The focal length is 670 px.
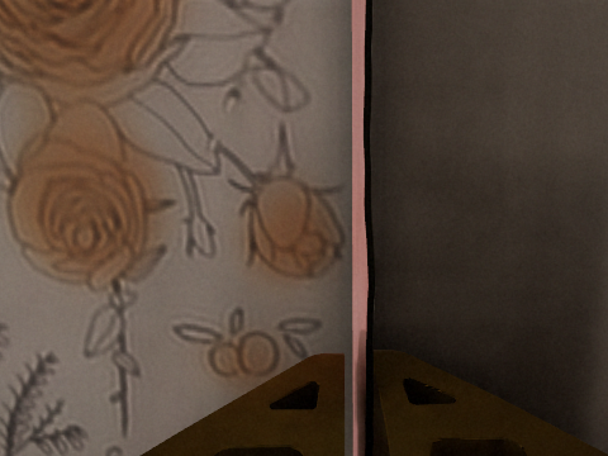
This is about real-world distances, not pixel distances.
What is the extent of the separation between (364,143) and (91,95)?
6.2 cm

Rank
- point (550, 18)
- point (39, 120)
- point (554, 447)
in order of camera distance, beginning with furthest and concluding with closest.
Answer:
1. point (39, 120)
2. point (550, 18)
3. point (554, 447)

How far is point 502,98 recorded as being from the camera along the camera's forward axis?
0.330ft

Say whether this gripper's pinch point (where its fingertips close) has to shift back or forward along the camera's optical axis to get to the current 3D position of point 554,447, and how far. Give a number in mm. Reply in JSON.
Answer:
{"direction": "back", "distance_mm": 27}

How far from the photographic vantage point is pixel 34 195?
0.411 ft

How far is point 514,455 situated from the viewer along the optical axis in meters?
0.07

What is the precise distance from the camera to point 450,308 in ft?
0.35

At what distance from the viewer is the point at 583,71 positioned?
9.9cm

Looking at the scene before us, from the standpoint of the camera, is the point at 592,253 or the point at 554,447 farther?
the point at 592,253

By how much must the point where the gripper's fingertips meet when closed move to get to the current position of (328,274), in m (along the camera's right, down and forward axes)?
(-0.003, -0.012, 0.024)

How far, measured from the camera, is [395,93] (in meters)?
0.10

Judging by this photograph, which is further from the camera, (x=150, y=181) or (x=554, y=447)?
(x=150, y=181)

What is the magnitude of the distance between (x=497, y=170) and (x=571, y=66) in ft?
0.06

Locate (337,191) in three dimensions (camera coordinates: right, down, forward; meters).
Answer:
(0.006, -0.006, 0.119)

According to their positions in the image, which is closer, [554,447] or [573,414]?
[554,447]

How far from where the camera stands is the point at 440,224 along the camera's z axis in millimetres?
105

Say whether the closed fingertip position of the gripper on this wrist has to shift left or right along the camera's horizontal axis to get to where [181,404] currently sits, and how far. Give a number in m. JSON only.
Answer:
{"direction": "left", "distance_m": 0.032}

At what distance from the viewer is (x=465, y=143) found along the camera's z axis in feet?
0.34

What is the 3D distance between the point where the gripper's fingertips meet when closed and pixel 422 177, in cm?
3.1

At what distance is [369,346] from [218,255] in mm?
50

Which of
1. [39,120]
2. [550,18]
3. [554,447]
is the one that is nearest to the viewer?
[554,447]

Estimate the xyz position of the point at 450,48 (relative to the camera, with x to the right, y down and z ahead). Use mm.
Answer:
(22, -27, 99)

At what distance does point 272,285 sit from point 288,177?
2.1 cm

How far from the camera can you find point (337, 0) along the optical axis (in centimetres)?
11.0

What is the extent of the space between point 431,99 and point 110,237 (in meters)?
0.06

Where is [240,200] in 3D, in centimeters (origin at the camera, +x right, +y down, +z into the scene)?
(-1.2, -0.5, 12.2)

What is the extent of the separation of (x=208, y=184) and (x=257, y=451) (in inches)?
2.26
